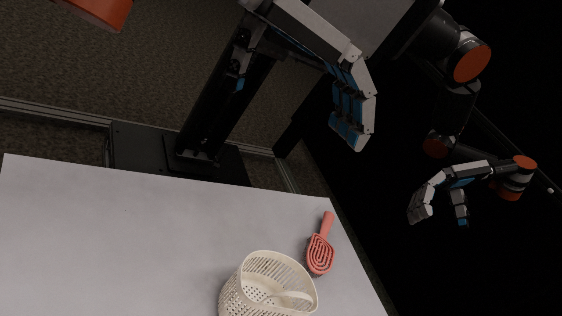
how much further is the pink hairbrush at (314, 261) than the white plastic basket at (280, 294) from the cam
No need to be exact. Answer: 0.3m
Report the depth value at point (527, 302). No need to be exact. Answer: 1.5m
Please tell me the depth of point (368, 154) as seen from the camera. No need to be exact. Answer: 2.2m
Is point (561, 206) less than 2m from the camera? Answer: yes
Compute the norm of the vector from the white plastic basket at (280, 294) to the pink hairbrush at (314, 261). No need to be exact. Answer: 0.3m
Who's farther from the camera here, point (370, 201) or point (517, 34)? Answer: point (370, 201)
Looking at this photo, what's the depth of point (225, 93)? No need to be exact. Answer: 1.2m
